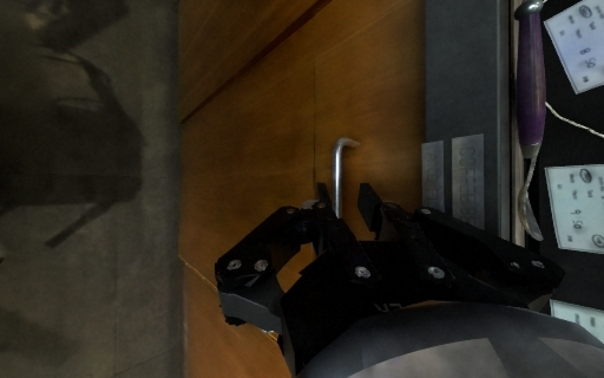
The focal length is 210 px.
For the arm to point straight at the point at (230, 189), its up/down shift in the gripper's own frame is 9 centimeters down.
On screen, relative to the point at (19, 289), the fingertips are higher.
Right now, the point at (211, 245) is 39 centimeters from the gripper tips.
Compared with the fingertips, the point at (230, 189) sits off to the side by 16 centimeters left.
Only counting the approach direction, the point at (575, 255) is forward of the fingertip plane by 2 centimeters.
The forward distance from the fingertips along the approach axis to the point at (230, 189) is 22 centimeters.
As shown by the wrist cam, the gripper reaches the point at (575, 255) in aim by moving down.
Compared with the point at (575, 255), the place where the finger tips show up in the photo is higher.
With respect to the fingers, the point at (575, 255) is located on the right.
